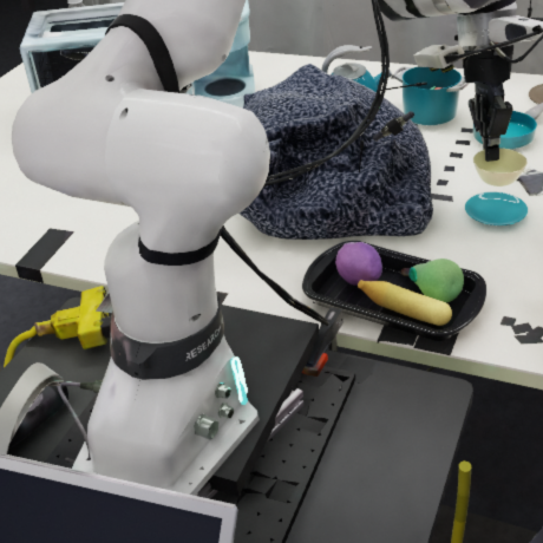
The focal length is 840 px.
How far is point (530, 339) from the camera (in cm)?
112.5
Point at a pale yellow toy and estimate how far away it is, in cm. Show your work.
Position in the image: (399, 305)
Edge pixels: (357, 285), (450, 317)
Apparent size = √((450 − 357)² + (317 − 285)²) = 98 px
True size ≈ 13.4 cm
Depth = focal length × true size / apparent size = 840 × 13.4 / 98 = 114.9 cm
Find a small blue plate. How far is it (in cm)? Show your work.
Position in the image: (495, 210)
Edge pixels: (465, 208), (527, 208)
Apparent size = 527 − 465 = 62 px
True size ≈ 9.8 cm
Depth = focal length × true size / apparent size = 840 × 9.8 / 62 = 132.8 cm
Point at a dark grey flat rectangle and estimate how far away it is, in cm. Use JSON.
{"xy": [538, 182], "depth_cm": 143.2}
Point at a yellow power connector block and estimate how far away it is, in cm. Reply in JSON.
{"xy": [79, 316], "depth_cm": 115.8}
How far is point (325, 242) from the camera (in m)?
1.35
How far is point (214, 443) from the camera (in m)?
0.91
